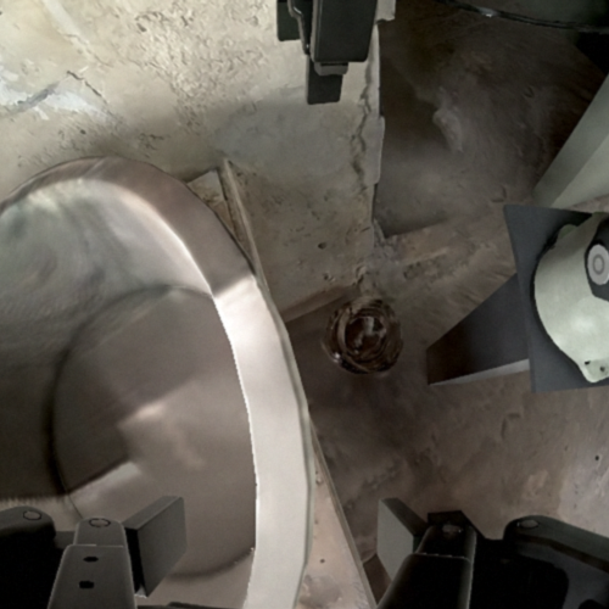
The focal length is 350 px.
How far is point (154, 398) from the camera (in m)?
0.386
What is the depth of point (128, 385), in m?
0.396
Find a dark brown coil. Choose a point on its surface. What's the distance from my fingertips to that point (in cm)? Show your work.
Where the fingertips would meet: at (280, 521), depth ≈ 11.4 cm
Dark brown coil: at (359, 320), depth ≈ 113.9 cm
Forward = object depth − fingertip depth = 113.9 − 11.4 = 102.5 cm
Right of the fingertips ≈ 20.8 cm
Down from the fingertips ≈ -16.1 cm
Distance = √(forward² + right² + down²) = √(102.5² + 20.8² + (-16.1)²) = 105.8 cm
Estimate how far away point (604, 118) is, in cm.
55.6
